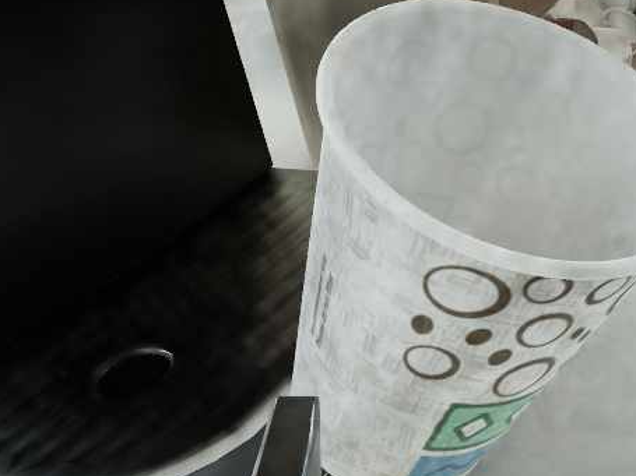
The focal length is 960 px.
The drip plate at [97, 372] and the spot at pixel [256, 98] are 36.4 cm apart.
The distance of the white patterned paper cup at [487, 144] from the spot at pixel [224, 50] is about 18.3 cm.
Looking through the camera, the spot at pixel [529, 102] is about 24.6 cm away.
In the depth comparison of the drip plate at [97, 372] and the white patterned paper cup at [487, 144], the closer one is the white patterned paper cup.
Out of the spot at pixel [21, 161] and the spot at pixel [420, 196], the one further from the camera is the spot at pixel [21, 161].
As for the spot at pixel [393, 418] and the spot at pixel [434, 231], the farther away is the spot at pixel [393, 418].
